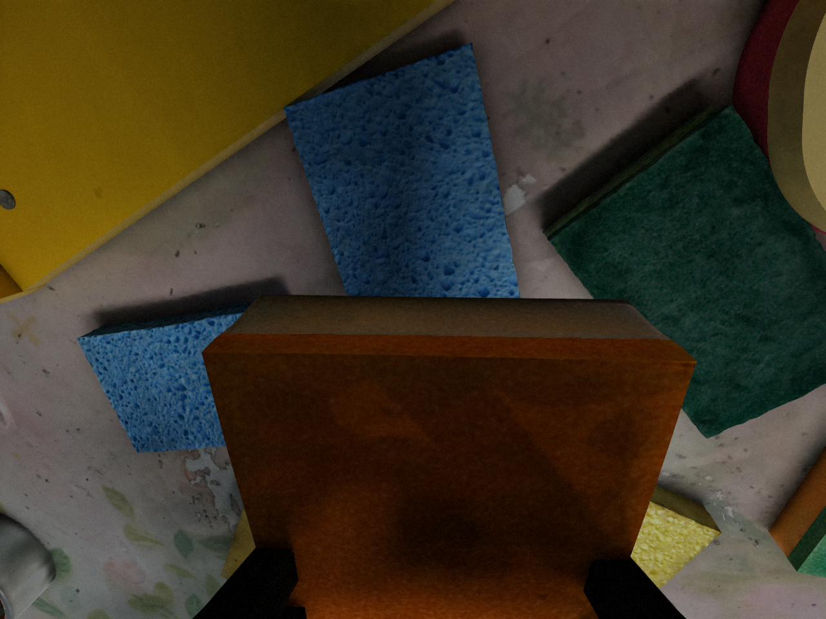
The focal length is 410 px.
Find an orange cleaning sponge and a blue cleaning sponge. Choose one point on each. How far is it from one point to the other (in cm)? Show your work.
Orange cleaning sponge: pixel (402, 521), depth ≈ 7.0 cm
Blue cleaning sponge: pixel (390, 186), depth ≈ 16.2 cm
Difference across the image ≈ 8.7 cm
Depth difference = 16.2 - 7.0 = 9.2 cm
Total distance = √(difference across the image² + depth difference²) = √(8.7² + 9.2²) = 12.7 cm
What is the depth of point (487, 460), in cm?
6.4
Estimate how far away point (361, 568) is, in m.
0.077
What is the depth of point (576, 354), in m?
0.056
